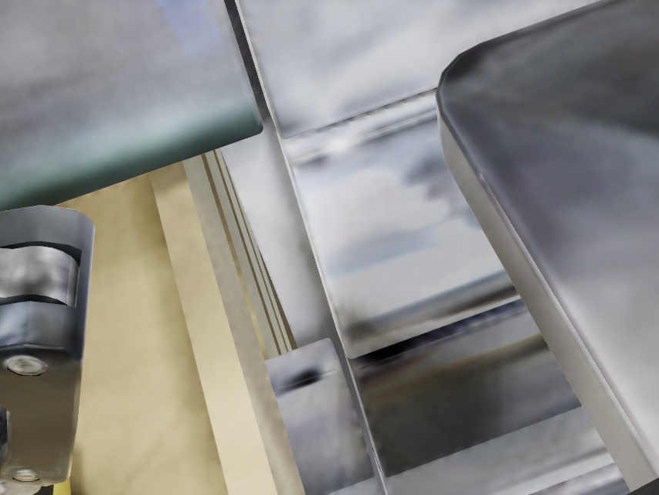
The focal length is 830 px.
Prompt: Guess how far the surface at column 380, row 260 is from the lens.
Response: 13.1 in

Prompt: Work out how far the surface at column 296, row 360 is from the camera's viewpoint.
Response: 15.6 in

Prompt: Do you think the surface at column 62, row 432 or the surface at column 297, row 407 is closer to the camera?
Response: the surface at column 62, row 432

Prompt: For this image, determine the depth of the surface at column 63, row 14.
Response: 8.9 in

Prompt: Not the pixel distance, the real one: how far is the surface at column 296, row 360 from the surface at column 380, row 260?
Response: 3.4 in

